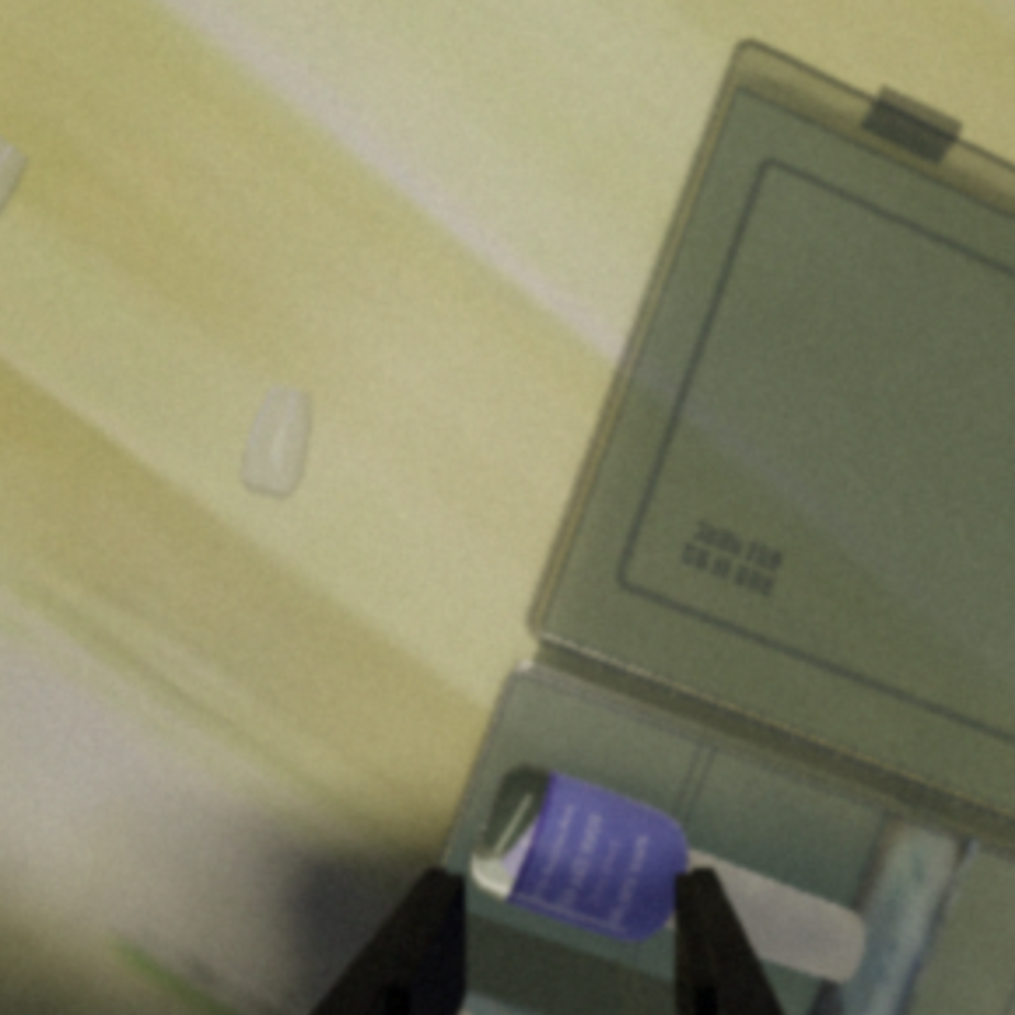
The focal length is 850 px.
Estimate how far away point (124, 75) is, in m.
0.18
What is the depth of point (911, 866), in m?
0.19
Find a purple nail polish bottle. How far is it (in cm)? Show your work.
Location: (610, 862)
Opposite edges: (560, 919), (604, 787)
Span in the image = √((604 − 560)² + (919 − 787)²) = 139 px
Actual span ≈ 2.8 cm
Depth = focal length × actual span ÷ span in the image = 850 × 2.8 ÷ 139 = 17.1 cm
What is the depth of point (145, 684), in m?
0.19
